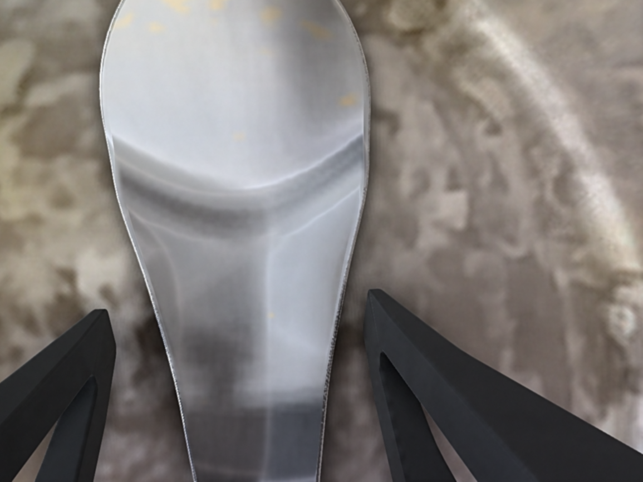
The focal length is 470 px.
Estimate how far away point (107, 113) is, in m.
0.110
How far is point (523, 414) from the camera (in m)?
0.062
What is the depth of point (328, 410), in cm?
12.0
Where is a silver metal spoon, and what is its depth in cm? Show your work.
Location: (236, 255)
Opposite edges: (121, 214), (361, 214)
Apparent size = 361 - 121 = 240 px
Real size ≈ 5.8 cm
Distance from the camera = focal length * real size / apparent size = 470 * 5.8 / 240 = 11.4 cm
